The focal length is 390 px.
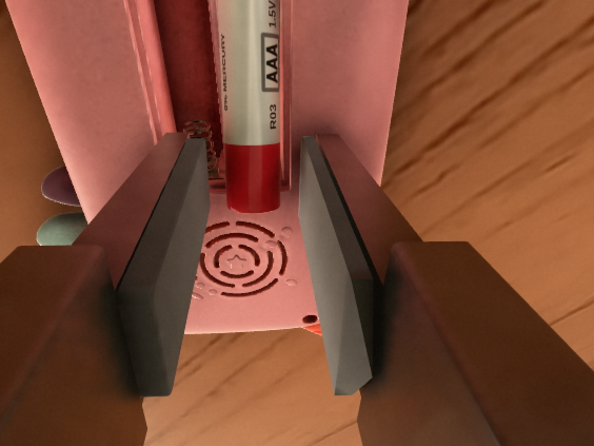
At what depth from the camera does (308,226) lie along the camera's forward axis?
6.3 centimetres

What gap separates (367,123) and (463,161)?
0.048 meters

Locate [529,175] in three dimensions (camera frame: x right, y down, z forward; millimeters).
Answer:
(66, -14, 114)

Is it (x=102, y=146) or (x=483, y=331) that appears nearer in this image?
(x=483, y=331)

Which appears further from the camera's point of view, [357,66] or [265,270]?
[265,270]

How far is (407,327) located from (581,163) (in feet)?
0.371

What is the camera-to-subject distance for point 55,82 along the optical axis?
0.209 ft

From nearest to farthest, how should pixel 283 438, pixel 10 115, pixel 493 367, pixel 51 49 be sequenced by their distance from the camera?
pixel 493 367
pixel 51 49
pixel 10 115
pixel 283 438

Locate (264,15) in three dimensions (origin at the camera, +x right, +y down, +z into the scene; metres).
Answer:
(-0.005, -0.032, 0.060)

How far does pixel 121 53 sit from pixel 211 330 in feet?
0.235

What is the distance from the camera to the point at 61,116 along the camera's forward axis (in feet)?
0.221

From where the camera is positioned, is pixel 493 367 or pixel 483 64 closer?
pixel 493 367

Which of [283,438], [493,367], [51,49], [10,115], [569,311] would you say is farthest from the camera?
[283,438]

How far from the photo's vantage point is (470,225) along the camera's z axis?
0.403 feet

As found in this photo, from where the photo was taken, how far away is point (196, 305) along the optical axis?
0.098m

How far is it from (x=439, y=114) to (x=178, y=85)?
0.210ft

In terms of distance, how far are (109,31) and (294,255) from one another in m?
0.057

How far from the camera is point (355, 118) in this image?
2.84 inches

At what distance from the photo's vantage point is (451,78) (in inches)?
3.71

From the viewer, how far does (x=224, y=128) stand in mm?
67

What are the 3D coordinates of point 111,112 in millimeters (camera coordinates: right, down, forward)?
(-33, -19, 67)

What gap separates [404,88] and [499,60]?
0.073ft

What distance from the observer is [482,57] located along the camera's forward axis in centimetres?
9.2
